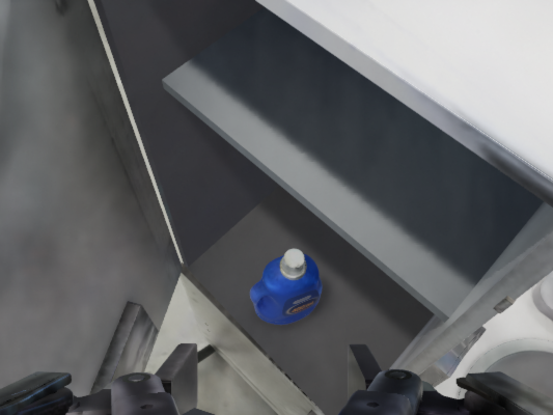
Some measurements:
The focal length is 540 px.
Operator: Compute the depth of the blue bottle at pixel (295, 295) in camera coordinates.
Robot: 51.7 cm
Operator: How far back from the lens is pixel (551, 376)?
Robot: 51.9 cm
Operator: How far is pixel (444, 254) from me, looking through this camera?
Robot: 31.0 cm
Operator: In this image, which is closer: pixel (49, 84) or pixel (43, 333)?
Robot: Pixel (49, 84)
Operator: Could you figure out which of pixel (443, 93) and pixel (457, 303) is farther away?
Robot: Pixel (457, 303)
